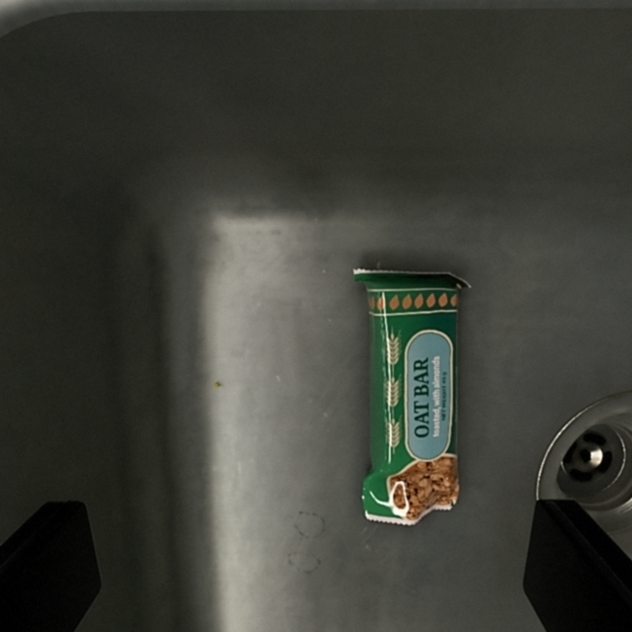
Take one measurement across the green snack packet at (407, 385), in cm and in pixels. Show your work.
Real size ≈ 13.1 cm
Edge pixels: (402, 523), (412, 272)
Size in the image = √((412 - 402)² + (523 - 272)²) = 251 px
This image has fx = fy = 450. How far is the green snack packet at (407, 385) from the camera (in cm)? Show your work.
Distance = focal length × real size / size in the image = 450 × 13.1 / 251 = 23.5 cm
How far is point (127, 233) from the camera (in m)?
0.21
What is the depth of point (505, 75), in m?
0.14
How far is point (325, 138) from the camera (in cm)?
18.0
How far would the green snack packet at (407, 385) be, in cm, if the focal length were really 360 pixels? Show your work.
Distance = focal length × real size / size in the image = 360 × 13.1 / 251 = 18.8 cm
